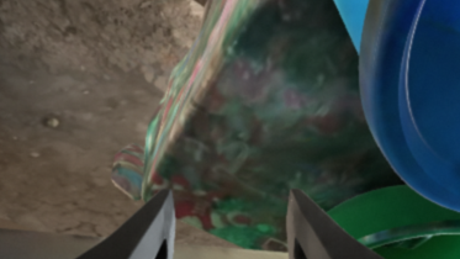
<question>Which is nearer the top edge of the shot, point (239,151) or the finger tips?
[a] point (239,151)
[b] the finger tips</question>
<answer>a</answer>
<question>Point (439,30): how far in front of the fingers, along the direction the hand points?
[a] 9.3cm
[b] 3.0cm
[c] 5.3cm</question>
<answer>c</answer>
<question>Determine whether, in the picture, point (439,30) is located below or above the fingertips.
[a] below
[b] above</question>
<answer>b</answer>
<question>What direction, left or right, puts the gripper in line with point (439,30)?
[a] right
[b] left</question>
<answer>a</answer>
